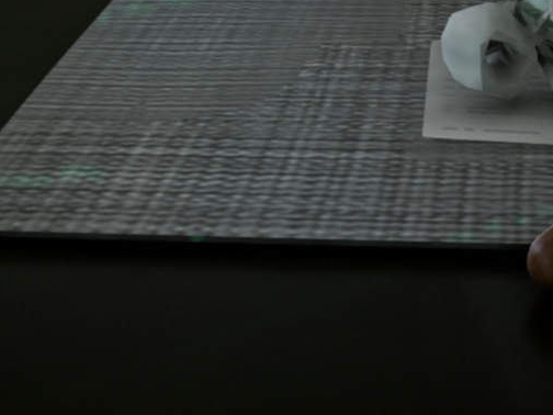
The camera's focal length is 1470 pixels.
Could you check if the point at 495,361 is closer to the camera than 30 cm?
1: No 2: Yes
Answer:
2
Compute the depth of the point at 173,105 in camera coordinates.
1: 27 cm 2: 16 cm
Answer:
1
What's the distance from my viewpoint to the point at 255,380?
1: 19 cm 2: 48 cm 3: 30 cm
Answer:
1
